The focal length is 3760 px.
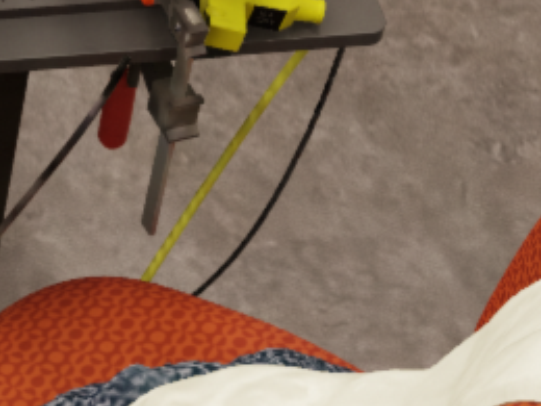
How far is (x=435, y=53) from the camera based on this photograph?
4.267 meters

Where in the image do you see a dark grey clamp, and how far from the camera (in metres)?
[165, 88], 3.145 metres

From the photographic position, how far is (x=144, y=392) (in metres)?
3.052

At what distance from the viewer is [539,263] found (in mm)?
2915

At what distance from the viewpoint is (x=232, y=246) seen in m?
4.005

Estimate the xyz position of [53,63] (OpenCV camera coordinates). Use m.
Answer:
(-0.178, -0.114, 3.091)

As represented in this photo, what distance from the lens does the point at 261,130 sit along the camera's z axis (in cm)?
413.3

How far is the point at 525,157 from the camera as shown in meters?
4.176

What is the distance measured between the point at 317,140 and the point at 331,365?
998mm

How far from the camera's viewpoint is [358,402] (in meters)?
2.928

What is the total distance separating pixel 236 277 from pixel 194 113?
0.841 meters

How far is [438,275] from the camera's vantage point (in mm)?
4028

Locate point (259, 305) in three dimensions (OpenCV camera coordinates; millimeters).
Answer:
(-12, 107, 3954)
